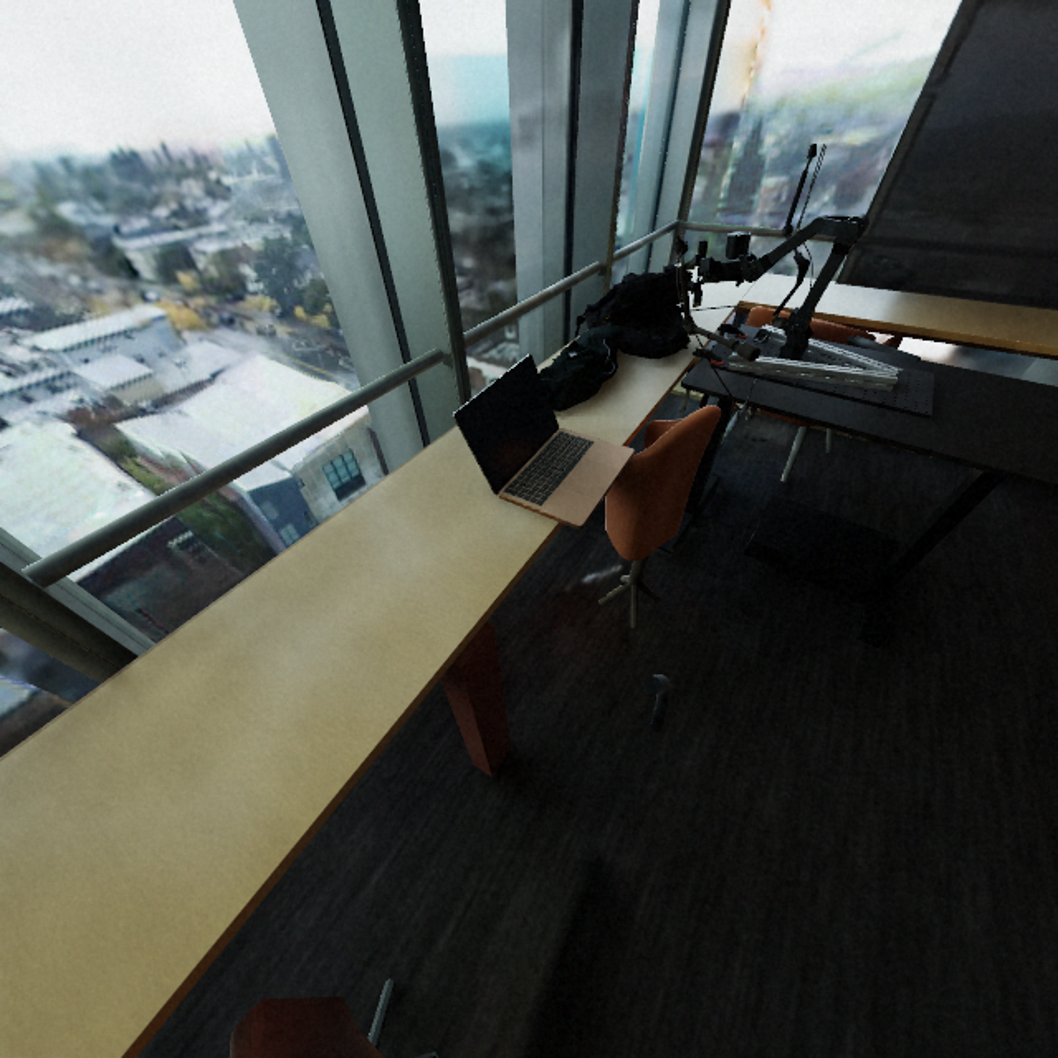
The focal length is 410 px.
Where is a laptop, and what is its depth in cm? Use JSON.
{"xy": [491, 427], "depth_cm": 95.9}
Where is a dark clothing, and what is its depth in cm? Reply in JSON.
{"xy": [572, 366], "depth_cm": 122.8}
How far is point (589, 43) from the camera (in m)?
1.34
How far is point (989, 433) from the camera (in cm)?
110.0
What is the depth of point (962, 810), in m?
1.14
